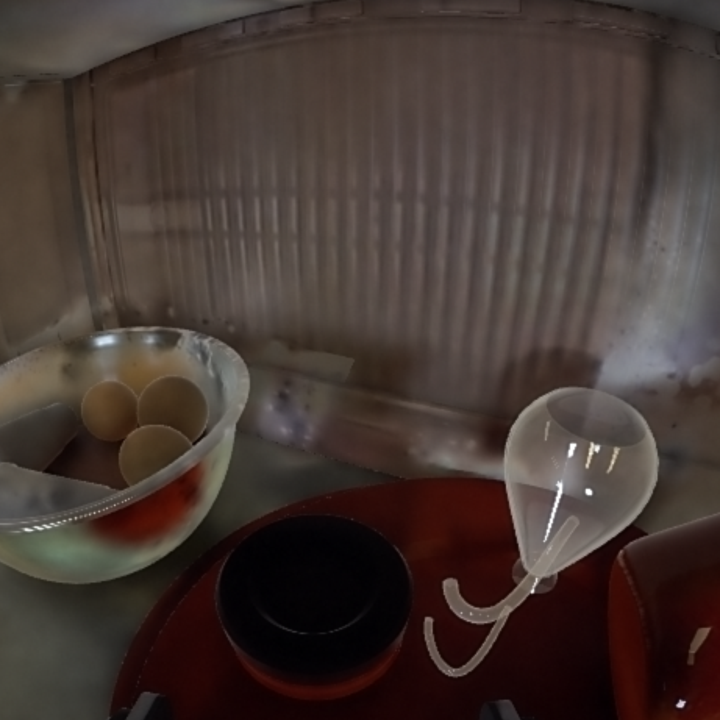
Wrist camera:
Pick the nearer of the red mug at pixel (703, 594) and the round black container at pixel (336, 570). red mug
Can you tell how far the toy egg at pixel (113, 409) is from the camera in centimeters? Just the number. 22.5
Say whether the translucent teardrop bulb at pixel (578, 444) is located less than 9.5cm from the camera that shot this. No
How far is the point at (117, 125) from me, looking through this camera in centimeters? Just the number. 23.5
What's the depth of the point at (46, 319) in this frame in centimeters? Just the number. 26.4
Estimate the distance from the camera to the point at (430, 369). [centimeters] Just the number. 22.9
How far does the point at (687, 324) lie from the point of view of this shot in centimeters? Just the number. 16.7
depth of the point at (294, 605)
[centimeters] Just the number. 12.8
